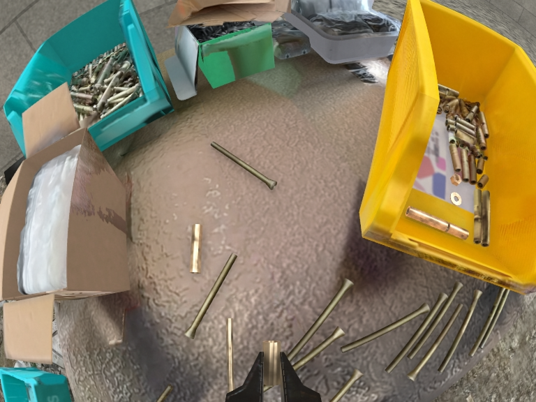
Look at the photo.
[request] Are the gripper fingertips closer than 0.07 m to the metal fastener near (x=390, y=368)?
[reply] nope
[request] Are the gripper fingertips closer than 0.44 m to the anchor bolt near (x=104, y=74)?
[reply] yep
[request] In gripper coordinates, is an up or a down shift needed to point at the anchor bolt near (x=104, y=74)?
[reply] up
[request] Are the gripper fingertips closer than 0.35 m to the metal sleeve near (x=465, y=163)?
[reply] yep
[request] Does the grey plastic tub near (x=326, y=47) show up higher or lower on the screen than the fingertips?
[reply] higher
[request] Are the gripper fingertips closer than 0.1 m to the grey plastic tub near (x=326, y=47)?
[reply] nope
